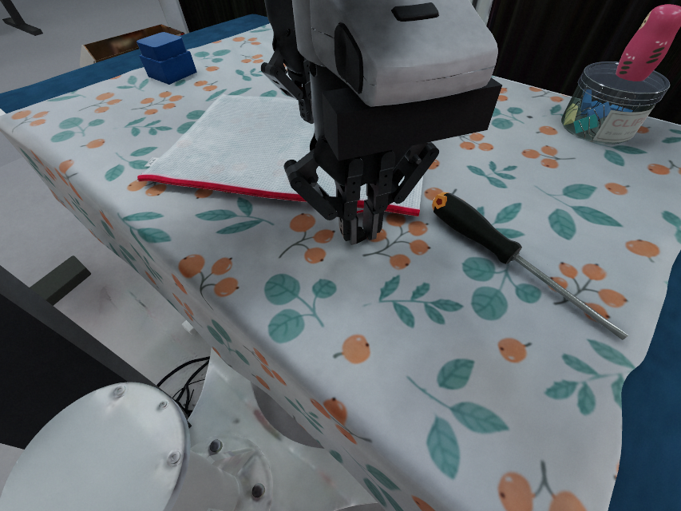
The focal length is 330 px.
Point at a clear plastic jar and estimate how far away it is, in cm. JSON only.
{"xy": [611, 124], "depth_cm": 43.1}
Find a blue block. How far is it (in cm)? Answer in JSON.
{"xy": [166, 57], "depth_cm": 57.5}
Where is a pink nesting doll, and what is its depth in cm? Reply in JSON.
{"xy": [664, 21], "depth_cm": 37.1}
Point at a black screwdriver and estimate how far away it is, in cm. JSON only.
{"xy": [451, 215], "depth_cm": 33.8}
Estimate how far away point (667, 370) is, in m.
0.258
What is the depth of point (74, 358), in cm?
47.6
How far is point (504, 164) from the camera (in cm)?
43.0
